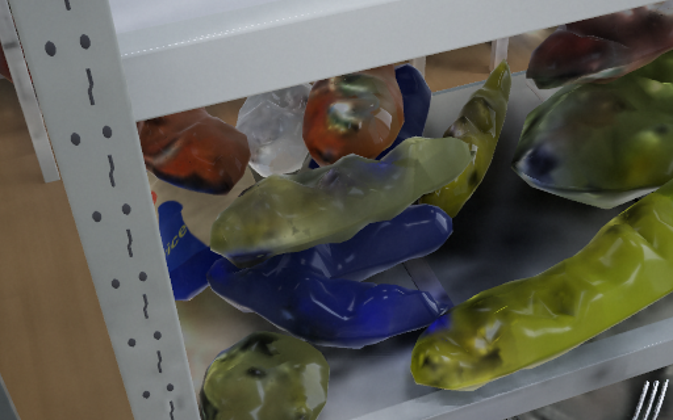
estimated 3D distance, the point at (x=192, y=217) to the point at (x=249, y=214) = 4.9 in
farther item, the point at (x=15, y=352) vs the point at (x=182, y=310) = the point at (x=15, y=352)
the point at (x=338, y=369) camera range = 35.9 in
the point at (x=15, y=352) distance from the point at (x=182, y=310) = 53.6 in
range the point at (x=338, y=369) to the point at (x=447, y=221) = 7.7 in
